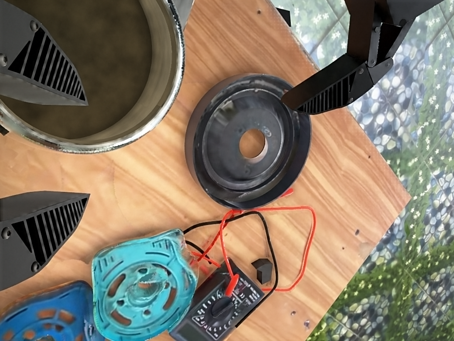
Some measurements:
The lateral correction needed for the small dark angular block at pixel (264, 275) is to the right.
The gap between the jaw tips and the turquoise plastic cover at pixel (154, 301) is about 30.1 cm.
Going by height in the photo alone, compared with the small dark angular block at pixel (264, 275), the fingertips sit higher.
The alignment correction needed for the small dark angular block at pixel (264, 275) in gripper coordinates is 8.7 cm right and 16.3 cm down.
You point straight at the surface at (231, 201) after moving 4.8 cm right and 5.8 cm down.
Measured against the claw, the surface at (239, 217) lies right.
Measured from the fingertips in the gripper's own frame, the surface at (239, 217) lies 5.6 cm right, 7.9 cm down and 29.1 cm forward.
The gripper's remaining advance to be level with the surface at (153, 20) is 13.6 cm.
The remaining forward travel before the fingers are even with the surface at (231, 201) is 27.7 cm.
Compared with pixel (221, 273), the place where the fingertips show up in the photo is higher.
